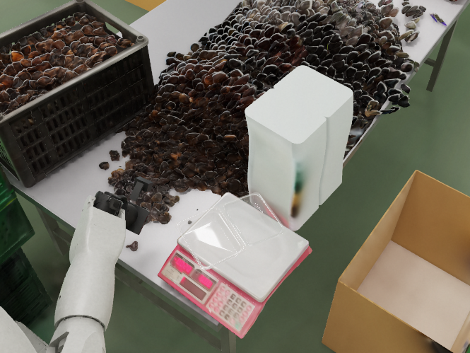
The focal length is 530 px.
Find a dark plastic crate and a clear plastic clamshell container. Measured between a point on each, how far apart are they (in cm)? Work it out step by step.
Dark plastic crate: pixel (10, 136), depth ≈ 153.4 cm
Clear plastic clamshell container: pixel (206, 246), depth ≈ 144.8 cm
Offset across the image ≈ 65.0 cm
Depth offset = 153.4 - 144.8 = 8.6 cm
Straight-line distance = sqrt(offset across the image^2 + depth offset^2) = sqrt(65.0^2 + 8.6^2) = 65.6 cm
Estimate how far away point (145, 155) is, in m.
1.782
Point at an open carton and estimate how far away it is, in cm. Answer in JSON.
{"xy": [448, 252], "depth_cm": 237.3}
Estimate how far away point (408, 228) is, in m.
2.444
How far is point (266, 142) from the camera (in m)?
1.413
